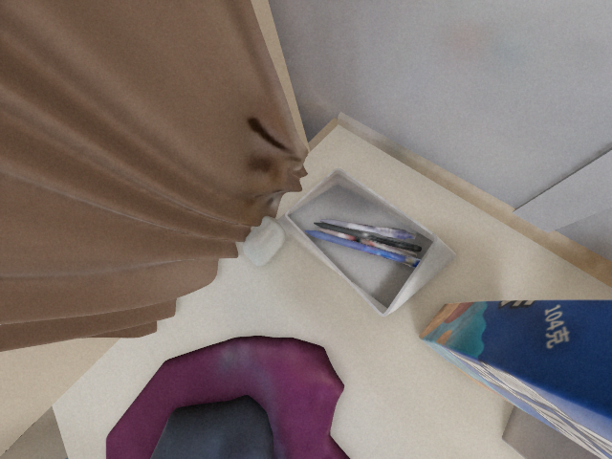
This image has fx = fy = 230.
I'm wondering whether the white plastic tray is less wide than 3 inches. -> no
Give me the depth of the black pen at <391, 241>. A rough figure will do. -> 12 inches
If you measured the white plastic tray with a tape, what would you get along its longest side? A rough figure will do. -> 8 inches
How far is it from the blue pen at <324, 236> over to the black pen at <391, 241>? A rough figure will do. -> 4 inches
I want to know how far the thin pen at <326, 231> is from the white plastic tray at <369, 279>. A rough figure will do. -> 4 inches
